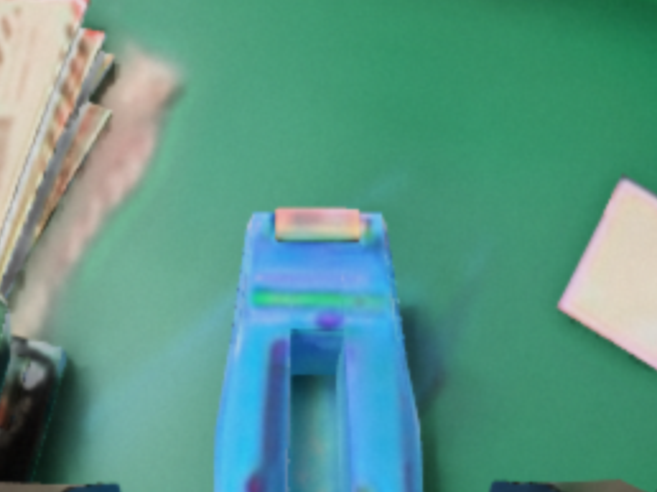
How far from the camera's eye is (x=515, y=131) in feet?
0.890

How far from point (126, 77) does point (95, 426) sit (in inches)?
4.59

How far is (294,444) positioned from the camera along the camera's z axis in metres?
0.220

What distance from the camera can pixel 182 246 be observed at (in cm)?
25.1

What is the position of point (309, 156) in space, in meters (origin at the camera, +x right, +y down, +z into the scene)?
(-0.006, -0.028, 0.264)

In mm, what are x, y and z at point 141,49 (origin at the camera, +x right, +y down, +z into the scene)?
(-63, -67, 277)

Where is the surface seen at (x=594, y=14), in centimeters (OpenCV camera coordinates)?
(9.9, -8.6, 29.2)

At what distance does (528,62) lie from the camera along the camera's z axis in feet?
0.925

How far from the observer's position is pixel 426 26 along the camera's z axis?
28.5 cm

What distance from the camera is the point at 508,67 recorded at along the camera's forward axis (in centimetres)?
28.1

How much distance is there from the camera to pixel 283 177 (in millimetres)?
261

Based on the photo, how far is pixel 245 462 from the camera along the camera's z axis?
179mm

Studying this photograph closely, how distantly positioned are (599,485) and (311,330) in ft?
0.307

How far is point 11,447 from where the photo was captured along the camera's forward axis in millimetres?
217
